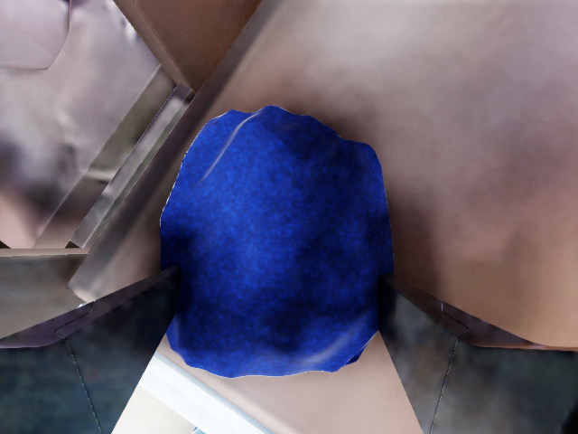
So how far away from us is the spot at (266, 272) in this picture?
About 3.6 in
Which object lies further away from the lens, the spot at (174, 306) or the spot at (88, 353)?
The spot at (174, 306)
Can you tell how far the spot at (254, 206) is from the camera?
About 3.8 in
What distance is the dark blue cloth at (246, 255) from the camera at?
About 3.7 in
